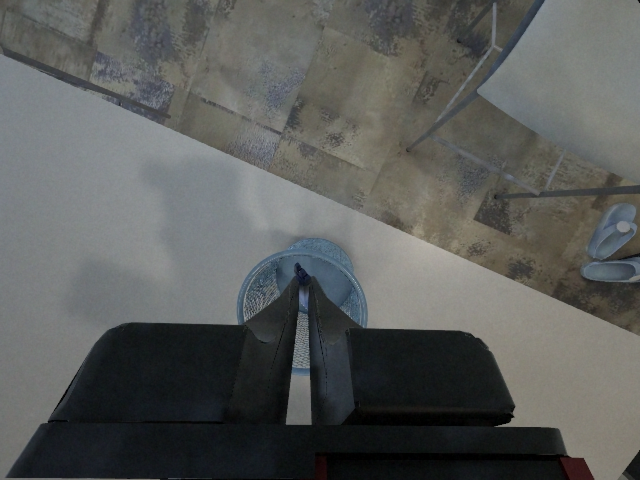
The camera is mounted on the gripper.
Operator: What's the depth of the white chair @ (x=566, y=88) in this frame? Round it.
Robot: roughly 51 centimeters
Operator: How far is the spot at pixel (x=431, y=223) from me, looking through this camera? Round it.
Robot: roughly 128 centimeters
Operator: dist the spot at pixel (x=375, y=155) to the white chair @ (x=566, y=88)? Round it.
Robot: roughly 78 centimeters
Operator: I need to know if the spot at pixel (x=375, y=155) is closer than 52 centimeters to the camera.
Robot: nope
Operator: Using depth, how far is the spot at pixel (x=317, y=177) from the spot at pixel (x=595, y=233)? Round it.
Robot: roughly 130 centimeters
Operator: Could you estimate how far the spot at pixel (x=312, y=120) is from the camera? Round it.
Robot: roughly 126 centimeters
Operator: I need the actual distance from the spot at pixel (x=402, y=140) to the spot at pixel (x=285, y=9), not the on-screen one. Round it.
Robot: roughly 80 centimeters
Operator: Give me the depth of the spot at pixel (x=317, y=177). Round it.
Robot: roughly 129 centimeters
